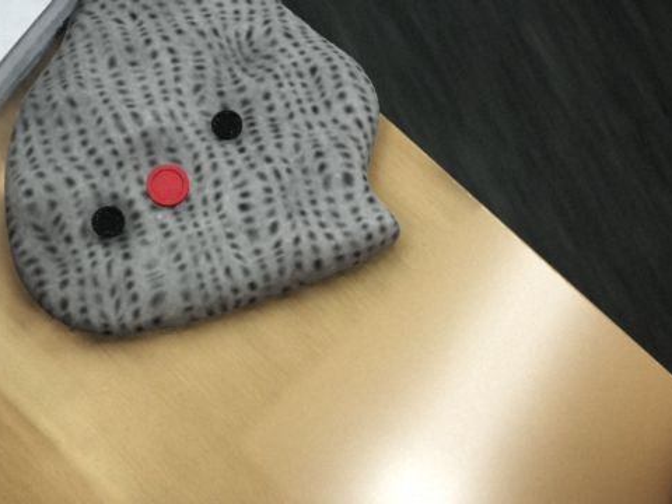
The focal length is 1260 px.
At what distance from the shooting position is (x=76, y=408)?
22.87 inches

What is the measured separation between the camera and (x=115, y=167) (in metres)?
0.590

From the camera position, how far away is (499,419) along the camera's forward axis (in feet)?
1.955

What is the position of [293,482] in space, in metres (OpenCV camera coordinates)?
(-0.020, 0.105, 0.577)

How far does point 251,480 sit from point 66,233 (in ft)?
0.470

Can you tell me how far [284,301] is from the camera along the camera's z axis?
0.607 meters

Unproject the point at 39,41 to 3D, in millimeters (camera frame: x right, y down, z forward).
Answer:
(-147, -105, 626)

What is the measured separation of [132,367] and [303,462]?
91mm

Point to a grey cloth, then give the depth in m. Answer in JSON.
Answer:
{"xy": [189, 217], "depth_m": 0.587}

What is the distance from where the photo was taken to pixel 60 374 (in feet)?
1.922

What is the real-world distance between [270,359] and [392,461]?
0.074 meters

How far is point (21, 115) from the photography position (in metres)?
0.602

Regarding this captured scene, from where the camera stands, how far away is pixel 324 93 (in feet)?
2.034

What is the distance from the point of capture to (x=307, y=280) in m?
0.600

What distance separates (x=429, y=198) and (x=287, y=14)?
12.0cm
